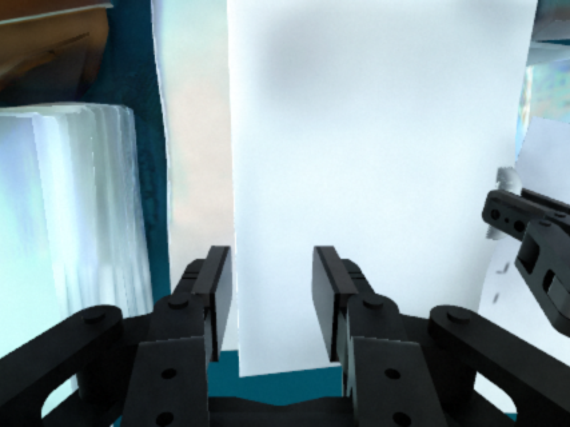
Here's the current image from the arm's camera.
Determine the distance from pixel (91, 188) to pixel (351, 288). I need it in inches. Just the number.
7.9
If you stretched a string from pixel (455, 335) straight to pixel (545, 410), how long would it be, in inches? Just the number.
0.7
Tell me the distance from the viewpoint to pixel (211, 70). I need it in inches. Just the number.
7.3
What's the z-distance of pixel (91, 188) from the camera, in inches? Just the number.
9.1
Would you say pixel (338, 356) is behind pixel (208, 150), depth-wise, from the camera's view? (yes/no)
no
